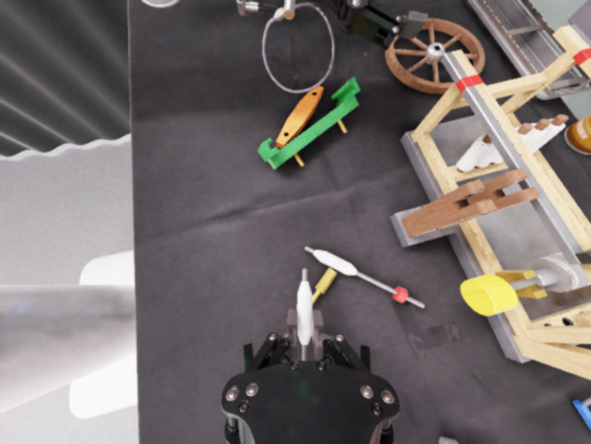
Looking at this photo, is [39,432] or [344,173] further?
[39,432]

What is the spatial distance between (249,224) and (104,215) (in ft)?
4.03

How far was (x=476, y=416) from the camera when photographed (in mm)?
180

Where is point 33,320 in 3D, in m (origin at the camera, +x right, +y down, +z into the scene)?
(-0.351, 0.132, 0.262)

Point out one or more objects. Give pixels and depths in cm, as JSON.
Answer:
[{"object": "orange wooden bar", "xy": [296, 117], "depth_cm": 26.0}, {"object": "yellow cylinder", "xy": [485, 289], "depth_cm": 15.0}, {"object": "wheel", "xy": [433, 51], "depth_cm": 27.7}, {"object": "grey utensil holder", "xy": [510, 40], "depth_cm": 27.9}, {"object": "spindle", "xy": [305, 336], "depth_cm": 15.6}, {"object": "green wooden beam", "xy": [344, 103], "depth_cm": 24.8}]

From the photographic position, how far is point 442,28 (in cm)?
30.1

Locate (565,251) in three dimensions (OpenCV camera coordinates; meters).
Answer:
(0.176, 0.019, 0.127)

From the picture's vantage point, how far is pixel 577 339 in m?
0.14

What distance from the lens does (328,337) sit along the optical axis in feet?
0.47

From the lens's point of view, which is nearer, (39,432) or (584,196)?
(584,196)

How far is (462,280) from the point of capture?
21.2 cm

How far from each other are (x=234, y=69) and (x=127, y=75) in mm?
900

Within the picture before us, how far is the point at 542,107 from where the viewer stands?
27.1cm

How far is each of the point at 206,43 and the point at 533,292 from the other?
1.644 ft

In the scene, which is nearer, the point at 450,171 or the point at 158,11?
the point at 450,171

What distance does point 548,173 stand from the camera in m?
0.21

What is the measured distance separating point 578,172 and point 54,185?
1.87 m

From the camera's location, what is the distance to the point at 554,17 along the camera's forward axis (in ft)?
1.45
